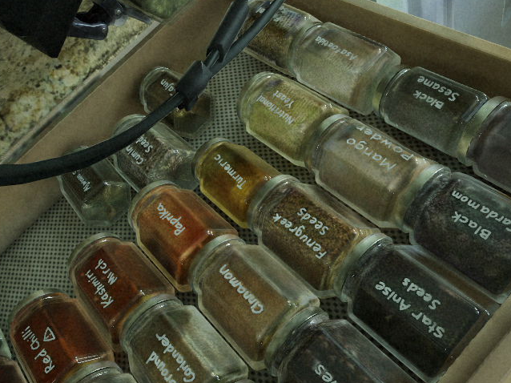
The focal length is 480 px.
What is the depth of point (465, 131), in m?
0.40
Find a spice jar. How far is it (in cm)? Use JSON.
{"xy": [62, 338], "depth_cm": 42.1}
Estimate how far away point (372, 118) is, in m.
0.51
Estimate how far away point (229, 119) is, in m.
0.58
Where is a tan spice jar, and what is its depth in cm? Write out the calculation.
Location: (243, 300)
Edges: (219, 331), (279, 263)
Apparent size = √((279 - 219)² + (331 - 263)²) = 91 px
True size ≈ 7.6 cm
Depth = focal length · true size / apparent size = 480 · 7.6 / 91 = 40.1 cm
